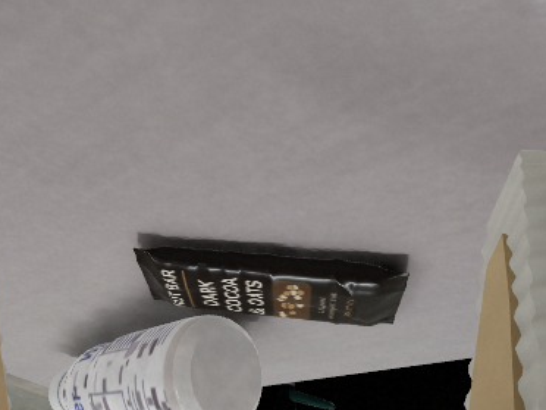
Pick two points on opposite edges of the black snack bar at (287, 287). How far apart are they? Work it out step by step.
Physical size: about 13.1 cm
Opposite edges: (143, 276), (402, 296)
Apparent size = sqrt((402 - 143)^2 + (296 - 276)^2) = 260 px
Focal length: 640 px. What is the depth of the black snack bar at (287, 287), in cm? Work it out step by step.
Distance = focal length * physical size / apparent size = 640 * 13.1 / 260 = 32.2 cm
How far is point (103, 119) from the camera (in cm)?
24.8
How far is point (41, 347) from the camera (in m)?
0.50
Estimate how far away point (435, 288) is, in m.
0.32
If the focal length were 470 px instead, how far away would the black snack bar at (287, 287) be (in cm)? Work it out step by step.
Distance = focal length * physical size / apparent size = 470 * 13.1 / 260 = 23.7 cm
